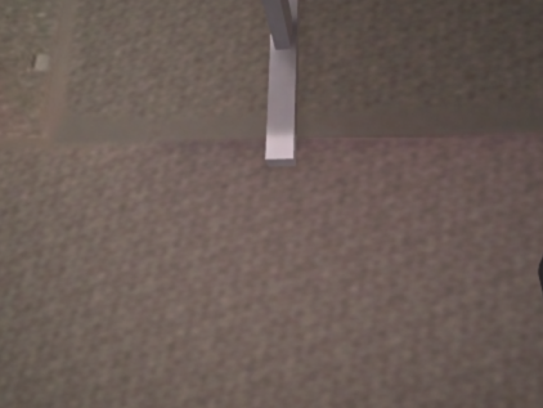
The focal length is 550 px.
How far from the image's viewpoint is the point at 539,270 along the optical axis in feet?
0.32

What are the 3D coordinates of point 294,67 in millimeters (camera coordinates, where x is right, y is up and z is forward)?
(42, 255, 1014)

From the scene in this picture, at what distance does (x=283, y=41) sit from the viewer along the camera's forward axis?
1002mm

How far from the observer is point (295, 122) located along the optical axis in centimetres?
100.0

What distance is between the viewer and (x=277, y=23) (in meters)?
0.95

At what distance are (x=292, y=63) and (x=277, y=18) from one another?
0.10 meters

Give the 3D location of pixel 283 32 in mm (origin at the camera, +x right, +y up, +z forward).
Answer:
(22, 307, 974)

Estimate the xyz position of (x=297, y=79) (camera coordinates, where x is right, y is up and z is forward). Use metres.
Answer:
(0.051, 0.241, 1.049)

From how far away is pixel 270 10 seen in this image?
0.91 meters

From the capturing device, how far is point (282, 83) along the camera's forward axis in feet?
3.31

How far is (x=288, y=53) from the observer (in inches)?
40.31

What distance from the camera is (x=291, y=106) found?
994 millimetres

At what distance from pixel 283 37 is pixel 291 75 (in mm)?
68

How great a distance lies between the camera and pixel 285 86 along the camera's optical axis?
39.61 inches

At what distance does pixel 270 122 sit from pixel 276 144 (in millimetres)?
44
